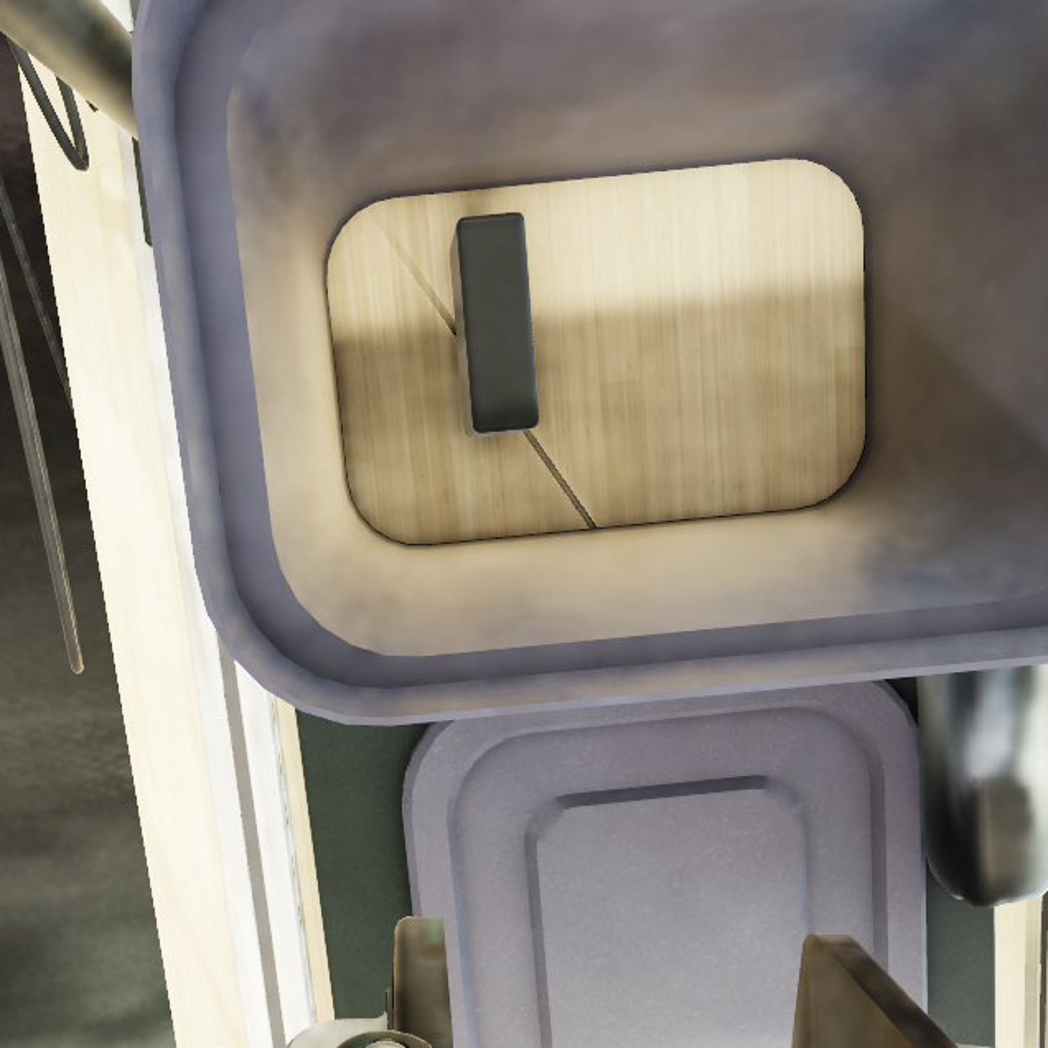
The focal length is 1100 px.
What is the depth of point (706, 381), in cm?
59.1
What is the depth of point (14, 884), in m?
1.41
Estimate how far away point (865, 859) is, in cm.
61.8
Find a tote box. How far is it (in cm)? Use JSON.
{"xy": [968, 74], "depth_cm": 46.7}
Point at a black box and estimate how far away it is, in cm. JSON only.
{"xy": [503, 276], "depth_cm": 50.9}
